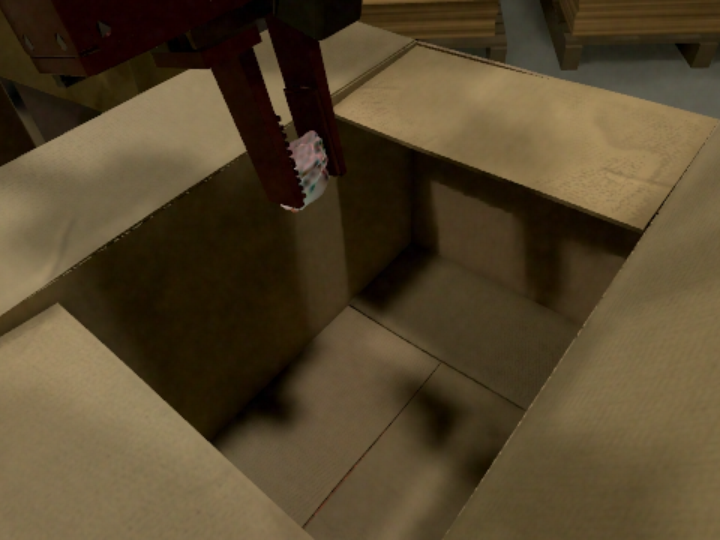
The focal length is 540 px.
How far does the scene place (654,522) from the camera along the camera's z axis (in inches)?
5.40

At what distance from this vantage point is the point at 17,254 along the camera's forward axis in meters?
0.32

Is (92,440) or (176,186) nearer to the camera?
(92,440)

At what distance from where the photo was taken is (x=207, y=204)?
14.70 inches

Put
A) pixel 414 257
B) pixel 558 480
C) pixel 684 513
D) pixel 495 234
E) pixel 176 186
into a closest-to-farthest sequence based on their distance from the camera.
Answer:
pixel 684 513, pixel 558 480, pixel 176 186, pixel 495 234, pixel 414 257

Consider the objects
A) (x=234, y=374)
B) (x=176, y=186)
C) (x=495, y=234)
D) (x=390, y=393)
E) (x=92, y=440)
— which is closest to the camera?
(x=92, y=440)

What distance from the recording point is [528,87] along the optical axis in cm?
43.0

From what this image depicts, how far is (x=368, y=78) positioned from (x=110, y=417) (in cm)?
33.6

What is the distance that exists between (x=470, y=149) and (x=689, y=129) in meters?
0.14

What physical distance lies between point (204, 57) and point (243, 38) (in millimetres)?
18

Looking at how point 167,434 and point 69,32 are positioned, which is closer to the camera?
point 69,32

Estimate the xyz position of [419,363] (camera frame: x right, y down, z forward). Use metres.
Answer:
(0.059, 0.095, 0.553)

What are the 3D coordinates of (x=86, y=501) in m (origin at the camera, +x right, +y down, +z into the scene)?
(-0.115, 0.098, 0.222)

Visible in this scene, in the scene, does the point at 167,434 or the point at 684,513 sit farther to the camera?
the point at 167,434

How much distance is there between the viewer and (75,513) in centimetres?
21.8

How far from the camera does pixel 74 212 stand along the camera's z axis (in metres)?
0.34

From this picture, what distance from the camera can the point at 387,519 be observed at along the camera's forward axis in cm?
44.7

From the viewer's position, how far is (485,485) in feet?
0.69

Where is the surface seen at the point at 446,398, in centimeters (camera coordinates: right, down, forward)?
(8.2, 12.3, 52.4)

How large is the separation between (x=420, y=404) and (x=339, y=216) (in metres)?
0.20

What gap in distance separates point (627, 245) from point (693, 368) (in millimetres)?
331

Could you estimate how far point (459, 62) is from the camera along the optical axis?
0.47m

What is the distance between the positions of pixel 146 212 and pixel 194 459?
170mm
